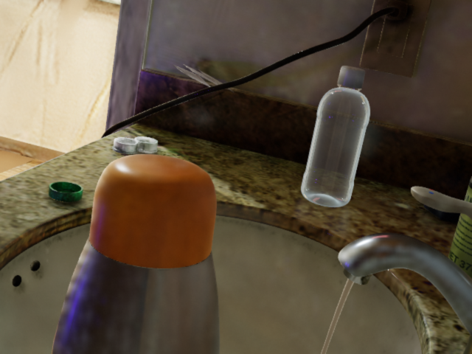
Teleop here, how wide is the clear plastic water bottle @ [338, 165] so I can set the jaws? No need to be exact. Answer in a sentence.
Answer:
The width of the clear plastic water bottle @ [338, 165] is 6 cm.
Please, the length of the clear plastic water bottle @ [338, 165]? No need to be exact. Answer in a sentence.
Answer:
The estimate for the length of the clear plastic water bottle @ [338, 165] is 14 cm.
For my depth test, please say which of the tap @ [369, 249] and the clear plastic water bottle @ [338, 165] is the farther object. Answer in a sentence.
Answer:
From the camera's viewpoint, the farther of the tap @ [369, 249] and the clear plastic water bottle @ [338, 165] is the clear plastic water bottle.
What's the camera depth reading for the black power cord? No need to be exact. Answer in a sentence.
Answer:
From the lens, the black power cord is about 87 cm away.
